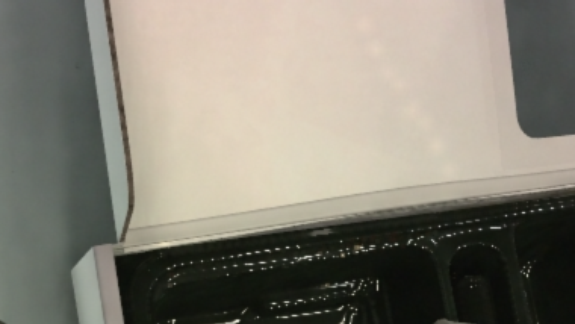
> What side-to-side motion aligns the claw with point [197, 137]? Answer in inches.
That's 0.4 inches to the left.
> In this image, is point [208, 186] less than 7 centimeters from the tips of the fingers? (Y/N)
N.
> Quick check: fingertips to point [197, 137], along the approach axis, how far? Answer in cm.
Around 13.4 centimeters to go.
